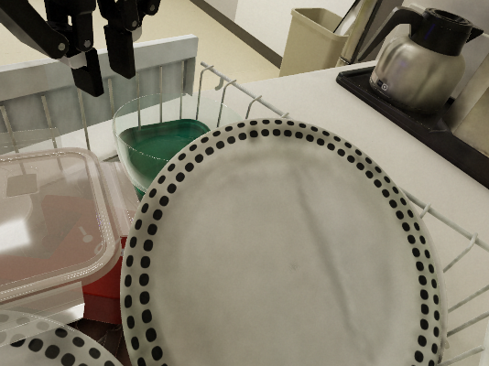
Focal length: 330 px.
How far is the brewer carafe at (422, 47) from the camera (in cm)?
62.3
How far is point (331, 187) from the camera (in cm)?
30.6
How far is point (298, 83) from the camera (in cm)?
68.1
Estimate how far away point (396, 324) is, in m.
0.27
